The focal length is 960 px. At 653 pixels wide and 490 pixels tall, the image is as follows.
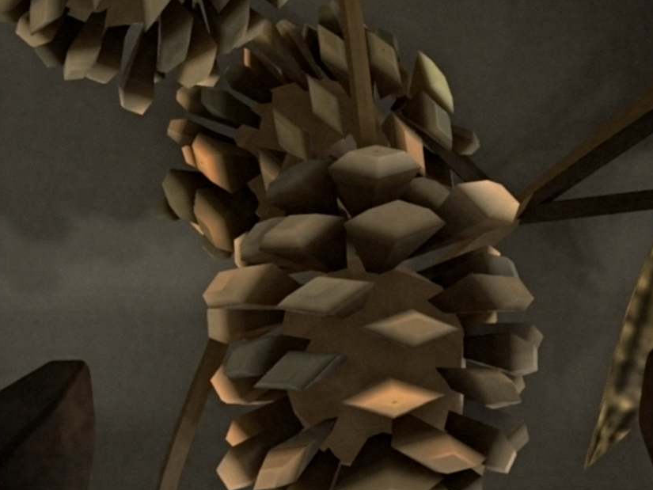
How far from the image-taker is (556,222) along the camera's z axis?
0.201 metres

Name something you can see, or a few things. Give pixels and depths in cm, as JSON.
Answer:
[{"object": "pinecone twig", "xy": [391, 413], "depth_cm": 10.7}]

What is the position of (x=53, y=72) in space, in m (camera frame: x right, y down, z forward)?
(-0.055, -0.035, 0.193)

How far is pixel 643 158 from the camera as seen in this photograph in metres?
0.200

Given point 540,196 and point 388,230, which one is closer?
point 388,230

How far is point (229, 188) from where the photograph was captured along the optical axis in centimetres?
15.4

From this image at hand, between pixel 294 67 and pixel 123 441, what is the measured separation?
9.0cm

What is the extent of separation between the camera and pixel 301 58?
0.547ft

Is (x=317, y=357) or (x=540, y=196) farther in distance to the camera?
(x=540, y=196)

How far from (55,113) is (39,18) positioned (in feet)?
0.273

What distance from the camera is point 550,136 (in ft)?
0.652

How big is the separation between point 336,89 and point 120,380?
3.12 inches

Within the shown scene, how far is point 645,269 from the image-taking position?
17.3 cm

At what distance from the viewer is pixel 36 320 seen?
0.650ft

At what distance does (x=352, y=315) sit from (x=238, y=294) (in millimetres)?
15

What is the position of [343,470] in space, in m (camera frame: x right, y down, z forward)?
(0.002, 0.032, 0.137)

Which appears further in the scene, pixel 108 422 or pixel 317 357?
pixel 108 422

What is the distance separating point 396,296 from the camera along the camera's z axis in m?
0.122
